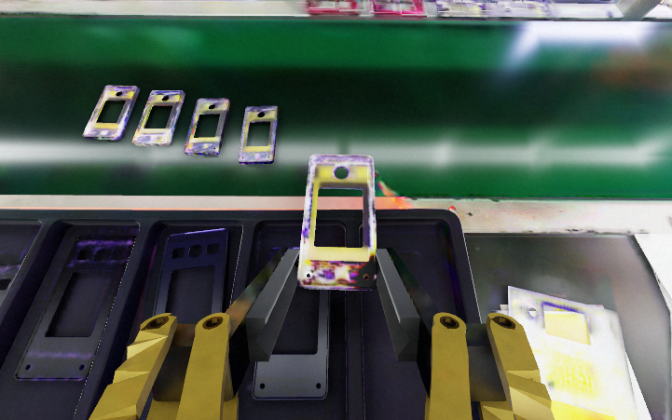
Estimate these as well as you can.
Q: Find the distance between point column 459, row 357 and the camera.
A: 60 mm.
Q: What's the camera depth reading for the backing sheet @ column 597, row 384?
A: 214 mm.
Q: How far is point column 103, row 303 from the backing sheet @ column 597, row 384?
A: 454 mm.
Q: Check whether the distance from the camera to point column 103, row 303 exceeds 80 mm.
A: Yes.
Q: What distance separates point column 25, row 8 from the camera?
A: 460 mm.
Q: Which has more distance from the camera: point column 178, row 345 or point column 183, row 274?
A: Point column 183, row 274.
